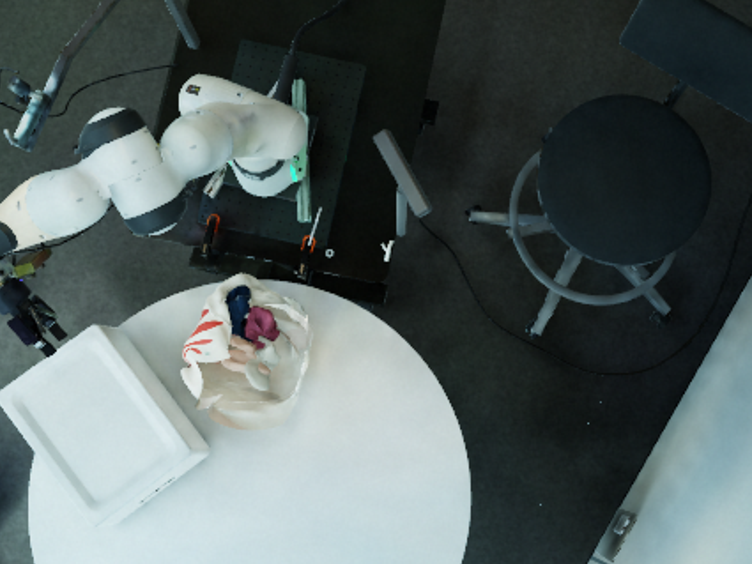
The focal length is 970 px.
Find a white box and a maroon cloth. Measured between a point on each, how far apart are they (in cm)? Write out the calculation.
White box: at (71, 407), depth ≈ 208.6 cm
Maroon cloth: at (262, 322), depth ≈ 212.5 cm
Gap across the image ≈ 44.4 cm
Depth gap = 212.5 - 208.6 = 3.9 cm
Distance = √(gap across the image² + depth gap²) = √(44.4² + 3.9²) = 44.6 cm
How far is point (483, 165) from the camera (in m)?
3.09
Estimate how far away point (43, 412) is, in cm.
208.3
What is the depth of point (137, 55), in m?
3.10
